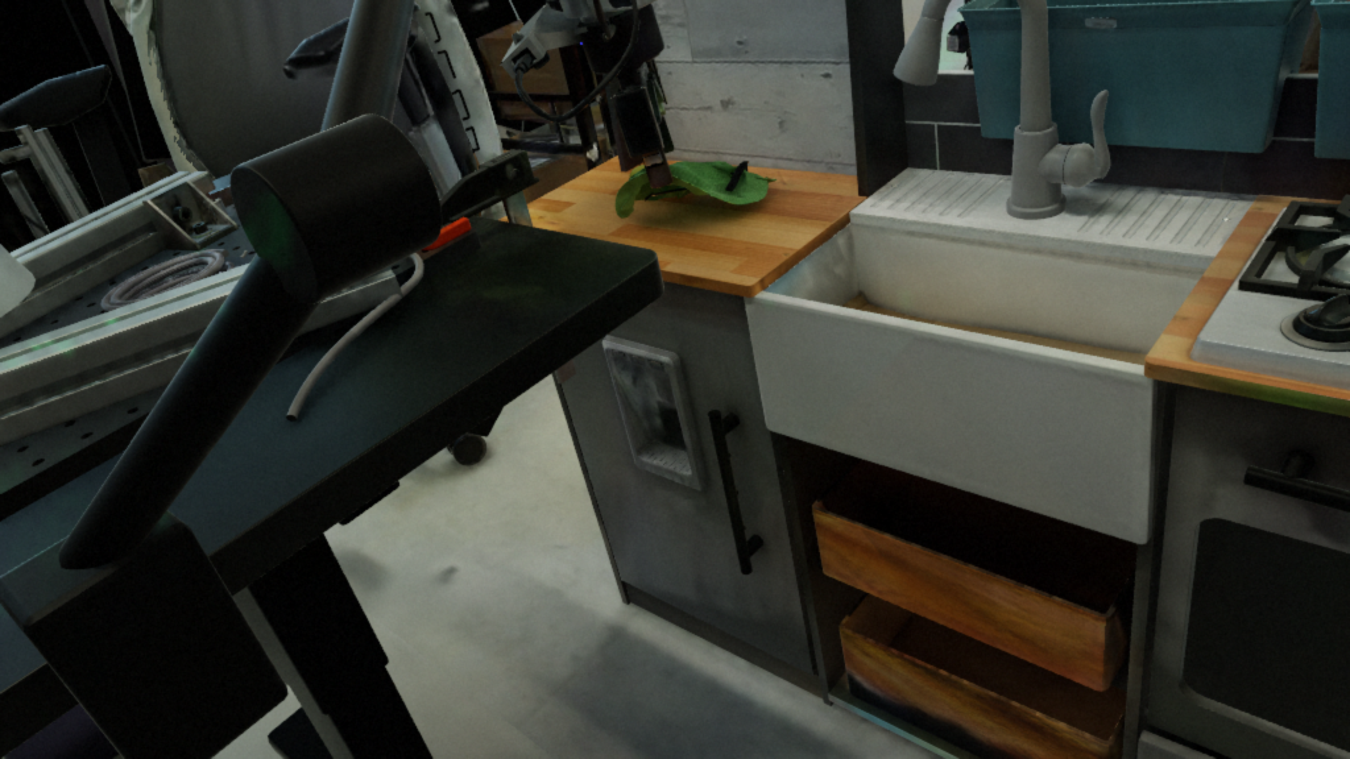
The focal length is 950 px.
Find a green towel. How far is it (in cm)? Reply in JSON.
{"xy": [729, 187], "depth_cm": 97.5}
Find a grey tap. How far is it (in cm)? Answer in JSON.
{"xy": [1038, 95], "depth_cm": 78.9}
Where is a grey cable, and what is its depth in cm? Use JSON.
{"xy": [307, 389], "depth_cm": 51.1}
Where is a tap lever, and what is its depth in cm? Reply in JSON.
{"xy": [1097, 165], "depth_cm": 78.6}
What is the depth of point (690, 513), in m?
1.108
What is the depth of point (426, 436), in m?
0.486
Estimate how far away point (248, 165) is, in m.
0.241
